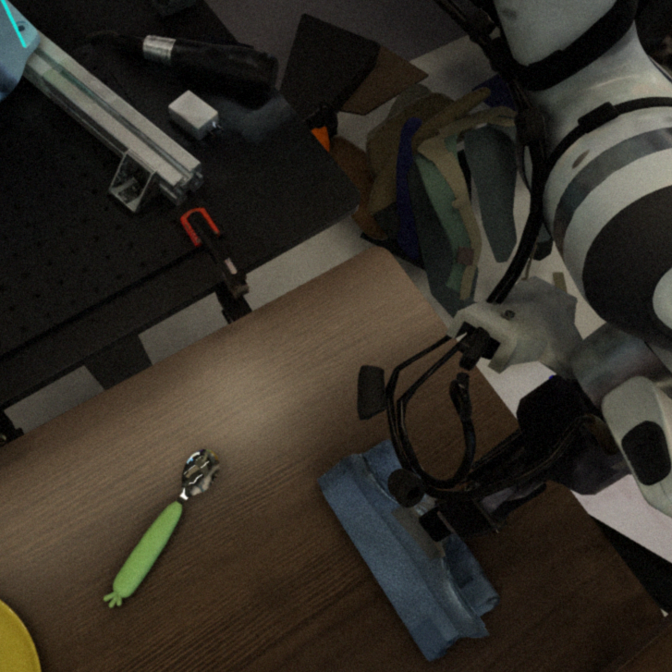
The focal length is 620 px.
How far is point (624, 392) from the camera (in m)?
0.350
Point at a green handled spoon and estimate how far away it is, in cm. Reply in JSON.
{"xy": [144, 558], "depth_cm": 53.5}
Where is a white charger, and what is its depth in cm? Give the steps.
Pixel: (196, 122)
Opposite edges: (174, 100), (212, 129)
Size in pixels = √((212 − 174)² + (129 − 100)²) = 48 px
Real size ≈ 5.2 cm
Depth = focal length × real size / size in pixels = 620 × 5.2 / 48 = 67.2 cm
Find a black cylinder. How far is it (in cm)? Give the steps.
Pixel: (180, 54)
Opposite edges: (118, 35), (277, 74)
Size in pixels = √((277 − 118)² + (74 − 35)²) = 164 px
Real size ≈ 19.7 cm
Depth = focal length × real size / size in pixels = 620 × 19.7 / 164 = 74.5 cm
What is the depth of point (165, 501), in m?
0.572
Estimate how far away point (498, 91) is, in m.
1.462
